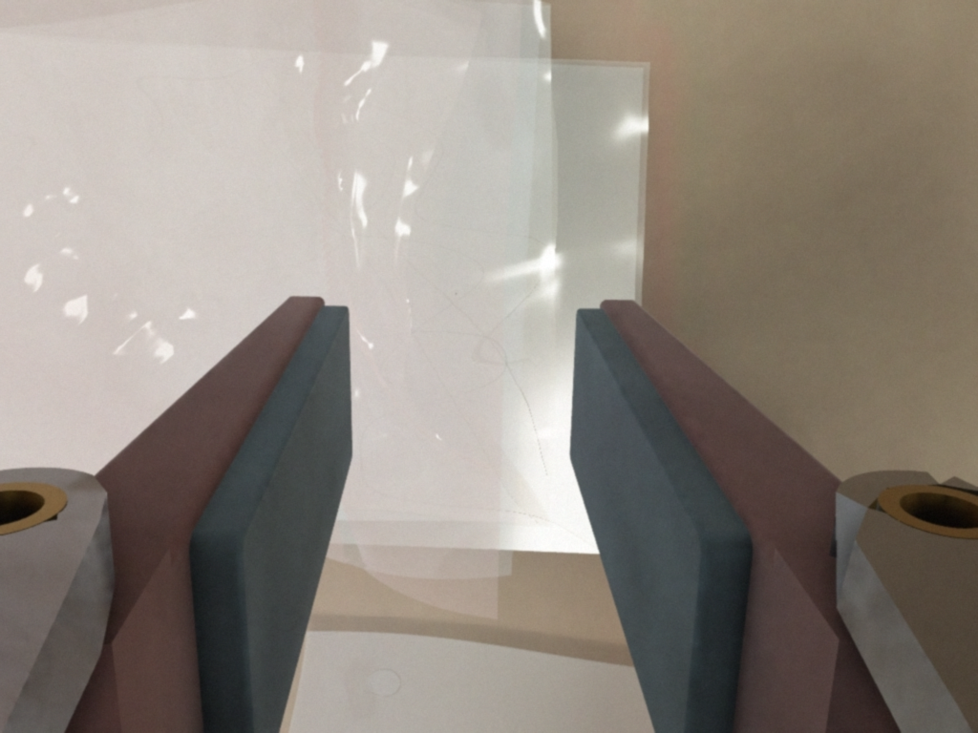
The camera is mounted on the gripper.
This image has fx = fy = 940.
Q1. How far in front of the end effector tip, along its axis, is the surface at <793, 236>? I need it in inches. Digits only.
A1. 2.4

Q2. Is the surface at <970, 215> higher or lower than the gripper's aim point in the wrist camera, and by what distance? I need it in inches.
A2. 0.5 up

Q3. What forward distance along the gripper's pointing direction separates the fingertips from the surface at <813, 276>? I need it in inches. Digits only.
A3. 2.3

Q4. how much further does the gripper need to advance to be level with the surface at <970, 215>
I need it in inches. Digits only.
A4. 2.1

